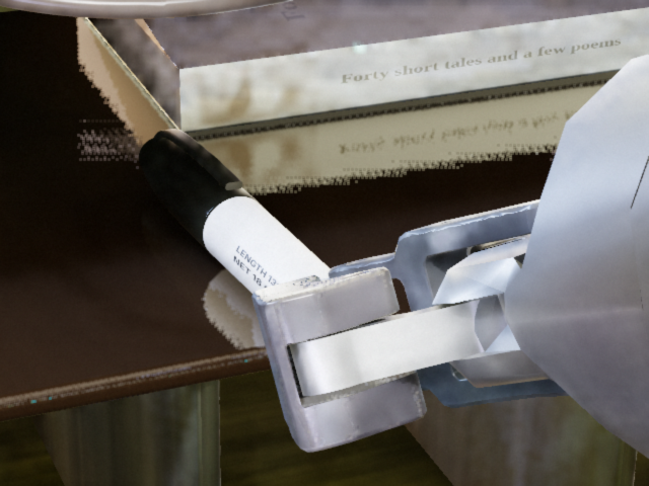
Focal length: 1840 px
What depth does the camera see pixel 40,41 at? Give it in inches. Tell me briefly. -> That's 24.7 in.
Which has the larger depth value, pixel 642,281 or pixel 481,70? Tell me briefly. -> Pixel 481,70 is deeper.
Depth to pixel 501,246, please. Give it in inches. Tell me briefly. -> Depth: 12.9 in.
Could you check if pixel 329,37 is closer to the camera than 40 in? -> yes
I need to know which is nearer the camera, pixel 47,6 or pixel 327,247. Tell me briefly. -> pixel 47,6
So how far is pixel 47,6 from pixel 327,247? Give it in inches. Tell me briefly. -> 7.1 in
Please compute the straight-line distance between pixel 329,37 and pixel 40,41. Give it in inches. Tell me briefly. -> It comes to 4.5 in.
